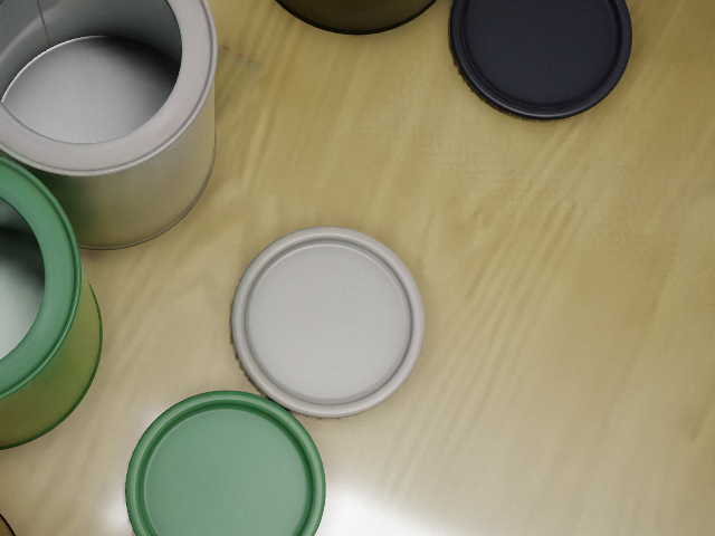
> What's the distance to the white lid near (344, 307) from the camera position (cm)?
86.8
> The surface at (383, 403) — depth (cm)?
86.4
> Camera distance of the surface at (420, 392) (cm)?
86.6
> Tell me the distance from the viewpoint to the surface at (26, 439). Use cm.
84.3
